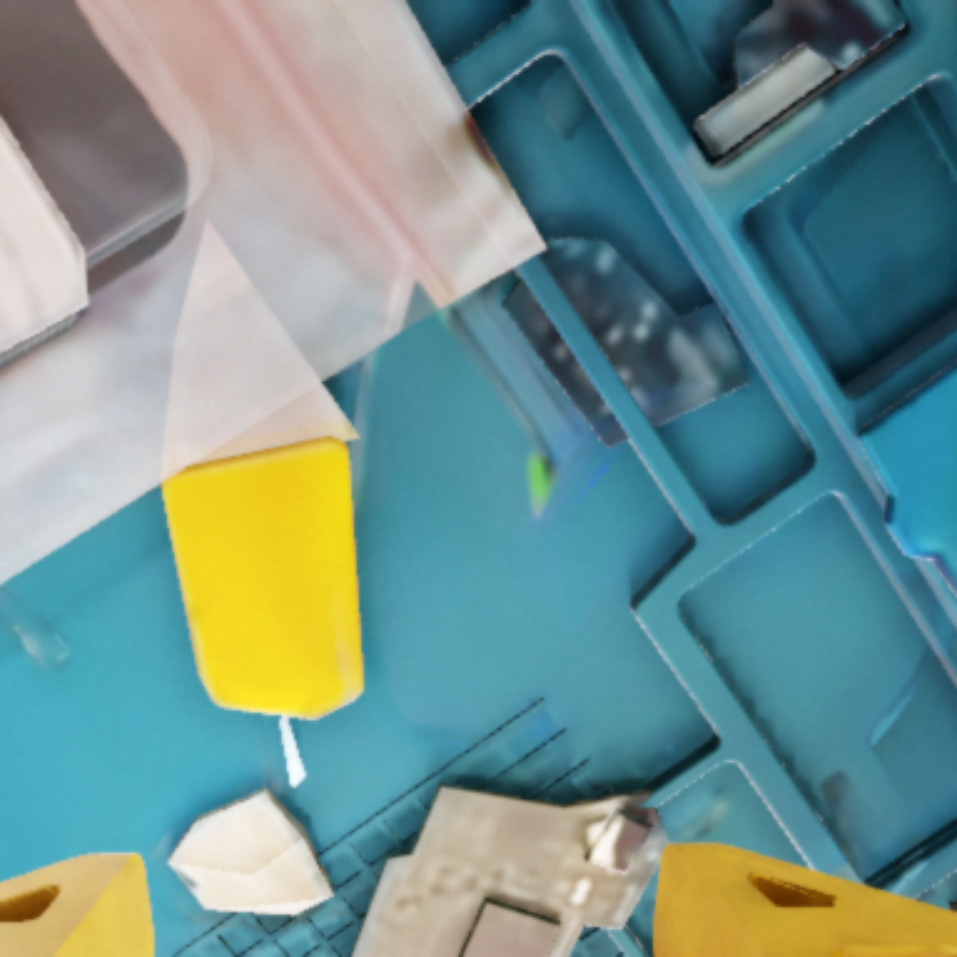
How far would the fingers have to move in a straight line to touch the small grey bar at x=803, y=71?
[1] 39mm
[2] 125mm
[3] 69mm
[2] 125mm
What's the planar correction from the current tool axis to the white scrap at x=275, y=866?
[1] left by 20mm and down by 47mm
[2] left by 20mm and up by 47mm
[1] left by 20mm and down by 47mm
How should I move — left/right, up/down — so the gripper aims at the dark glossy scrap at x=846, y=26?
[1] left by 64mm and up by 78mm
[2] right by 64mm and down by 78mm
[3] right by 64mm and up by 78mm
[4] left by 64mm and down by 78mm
[3] right by 64mm and up by 78mm
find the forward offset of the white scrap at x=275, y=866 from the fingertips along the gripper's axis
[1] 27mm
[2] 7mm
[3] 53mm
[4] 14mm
[3] 53mm
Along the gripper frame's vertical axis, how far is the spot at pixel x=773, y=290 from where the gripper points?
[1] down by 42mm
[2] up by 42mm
[2] up by 42mm
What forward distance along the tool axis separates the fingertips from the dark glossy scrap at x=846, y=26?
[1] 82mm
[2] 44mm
[1] 82mm
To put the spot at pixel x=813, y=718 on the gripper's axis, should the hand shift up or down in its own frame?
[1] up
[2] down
[2] down
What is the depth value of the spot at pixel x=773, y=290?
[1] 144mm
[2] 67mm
[1] 144mm
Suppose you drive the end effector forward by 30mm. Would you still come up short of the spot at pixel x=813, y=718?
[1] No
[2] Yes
[2] Yes
